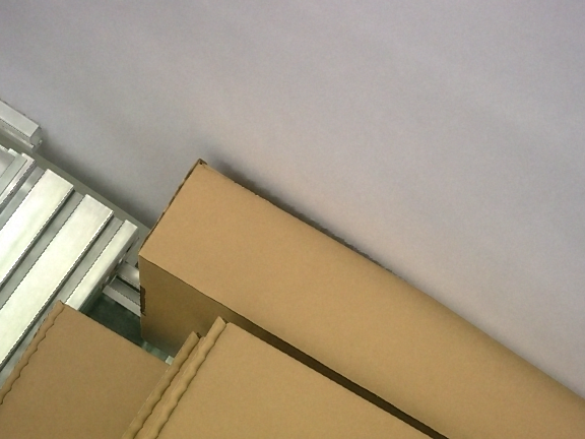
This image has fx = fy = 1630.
how far away is the spot at pixel (x=288, y=33) from the camera in this shot
Use a full sentence.
The spot at pixel (x=288, y=33) lies at roughly 67.5 cm from the camera.
Is the spot at pixel (x=230, y=314) more remote from the camera than the spot at pixel (x=241, y=22)? (yes/no)
Yes.
How far off is the spot at pixel (x=266, y=389) from whoever took this picture? Use a full sentence.
From the viewpoint of this photo, the spot at pixel (x=266, y=389) is 80.3 cm away.
Compute the depth of the spot at pixel (x=61, y=375) in camera coordinates. Use a full sentence.
By my estimate, the spot at pixel (x=61, y=375) is 92.1 cm from the camera.
Distance between the spot at pixel (x=61, y=375) and the spot at pixel (x=230, y=314) please
Use a full sentence.
The vector from the spot at pixel (x=61, y=375) to the spot at pixel (x=230, y=314) has a length of 13.1 cm.
Tell me the distance from the viewpoint to the spot at pixel (x=565, y=298). Use a full sentence.
The camera depth at the spot at pixel (x=565, y=298) is 73.2 cm.
The spot at pixel (x=516, y=328) is how far from the camera? Use a full sentence.
The spot at pixel (x=516, y=328) has a depth from the camera of 80.3 cm.
Quick check: how far is the spot at pixel (x=266, y=389) from the spot at pixel (x=565, y=298)? Use a full sentence.
In the real scene, the spot at pixel (x=266, y=389) and the spot at pixel (x=565, y=298) are separated by 16.0 cm, point to point.
